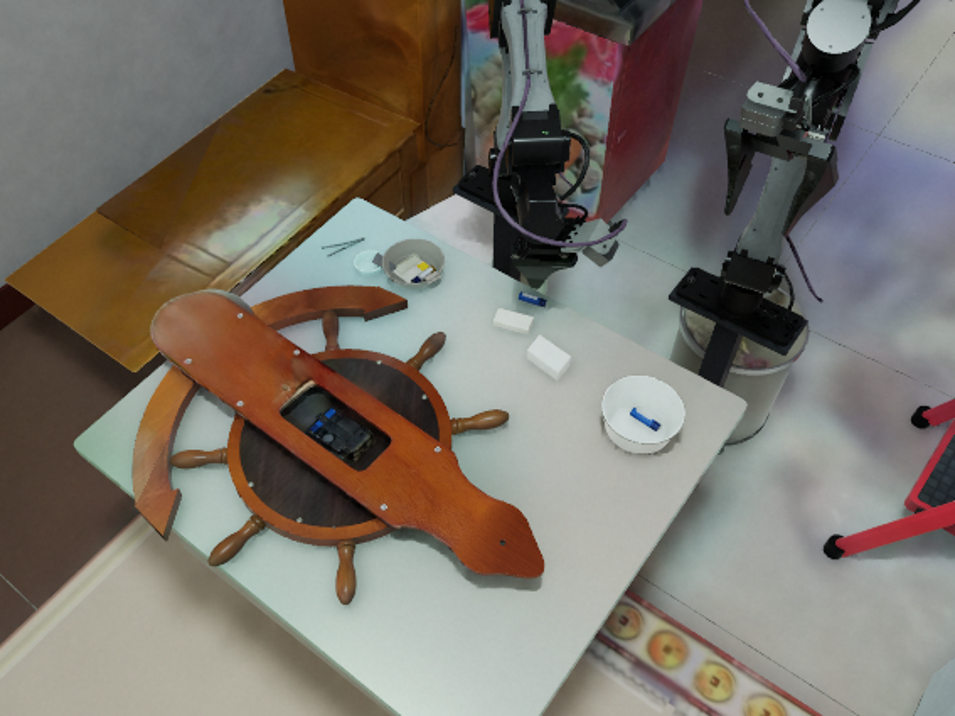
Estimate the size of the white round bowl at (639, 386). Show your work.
Real size ≈ 12.1 cm
Edges: (601, 413), (685, 413)
Size in the image = 685 - 601 = 84 px
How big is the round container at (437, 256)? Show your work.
Real size ≈ 10.9 cm
Edges: (382, 264), (444, 264)
Size in the image = 444 - 382 = 62 px
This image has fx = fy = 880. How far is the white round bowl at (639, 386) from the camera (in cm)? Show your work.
Distance = focal length × real size / size in the image = 880 × 12.1 / 84 = 126.8 cm
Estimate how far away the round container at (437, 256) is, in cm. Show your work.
Distance = focal length × real size / size in the image = 880 × 10.9 / 62 = 154.7 cm
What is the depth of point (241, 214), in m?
1.954
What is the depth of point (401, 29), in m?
1.927
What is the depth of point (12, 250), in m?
2.181
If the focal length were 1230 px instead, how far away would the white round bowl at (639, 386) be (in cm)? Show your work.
Distance = focal length × real size / size in the image = 1230 × 12.1 / 84 = 177.2 cm
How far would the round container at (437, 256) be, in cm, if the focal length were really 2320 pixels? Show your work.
Distance = focal length × real size / size in the image = 2320 × 10.9 / 62 = 407.9 cm
